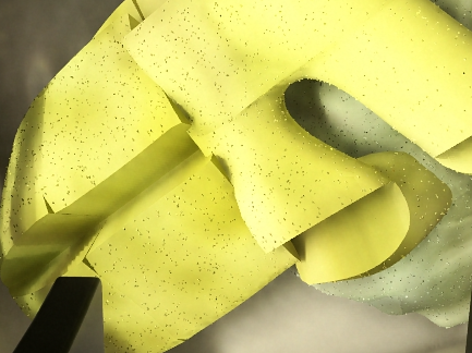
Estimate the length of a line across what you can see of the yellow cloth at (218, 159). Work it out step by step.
Real span: about 21.7 cm
Edges: (17, 304), (435, 4)
Span in pixels = sqrt((435 - 17)^2 + (304 - 4)^2) = 515 px
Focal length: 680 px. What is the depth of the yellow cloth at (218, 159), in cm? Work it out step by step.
Depth = focal length * real span / span in pixels = 680 * 21.7 / 515 = 28.7 cm
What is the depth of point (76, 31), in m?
0.377
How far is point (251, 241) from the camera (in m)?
0.280
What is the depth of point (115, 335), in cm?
30.5
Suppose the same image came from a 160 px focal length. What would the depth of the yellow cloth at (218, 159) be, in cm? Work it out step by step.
Depth = focal length * real span / span in pixels = 160 * 21.7 / 515 = 6.7 cm
